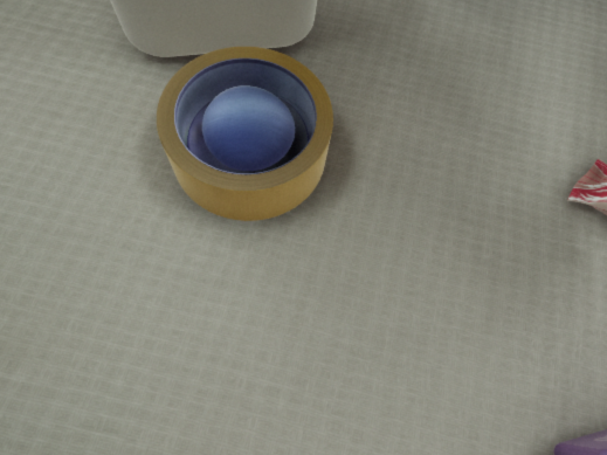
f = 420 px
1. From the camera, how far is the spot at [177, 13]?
around 0.253m
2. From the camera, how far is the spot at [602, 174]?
around 0.273m
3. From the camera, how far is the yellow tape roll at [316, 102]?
around 0.237m
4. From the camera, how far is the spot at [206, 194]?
around 0.228m
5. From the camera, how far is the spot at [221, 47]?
around 0.284m
